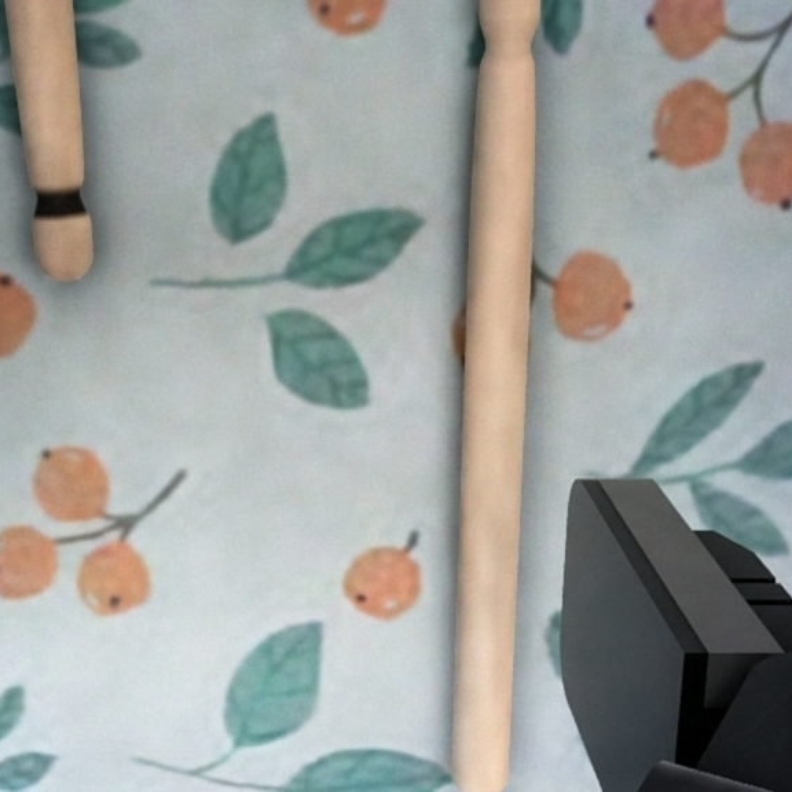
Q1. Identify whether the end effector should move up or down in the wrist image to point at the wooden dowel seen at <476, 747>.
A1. down

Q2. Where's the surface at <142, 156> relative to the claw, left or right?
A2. left

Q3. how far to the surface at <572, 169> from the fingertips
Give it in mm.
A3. about 255 mm

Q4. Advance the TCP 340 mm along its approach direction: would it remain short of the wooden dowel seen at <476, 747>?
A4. no

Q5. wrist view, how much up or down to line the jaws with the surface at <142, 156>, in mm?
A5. 13 mm up

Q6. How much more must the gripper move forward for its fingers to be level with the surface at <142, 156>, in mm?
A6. about 237 mm

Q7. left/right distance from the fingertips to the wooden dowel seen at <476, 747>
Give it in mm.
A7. 59 mm to the right

